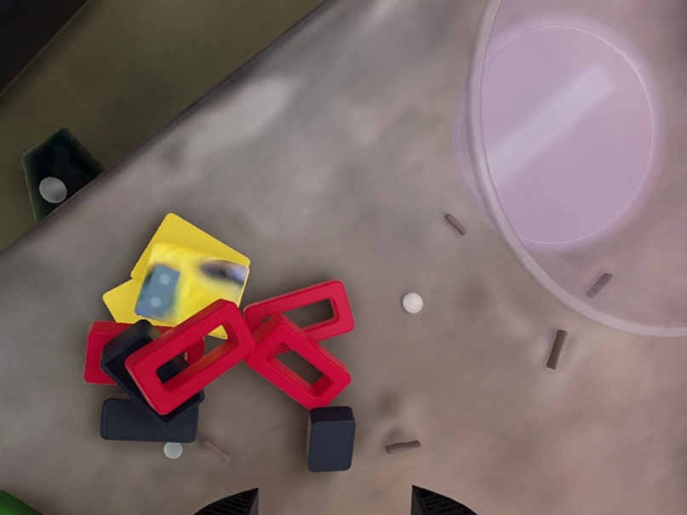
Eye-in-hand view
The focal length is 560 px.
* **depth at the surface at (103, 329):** 0.221 m
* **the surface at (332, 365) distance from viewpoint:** 0.241 m
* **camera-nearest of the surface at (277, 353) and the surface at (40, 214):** the surface at (277, 353)
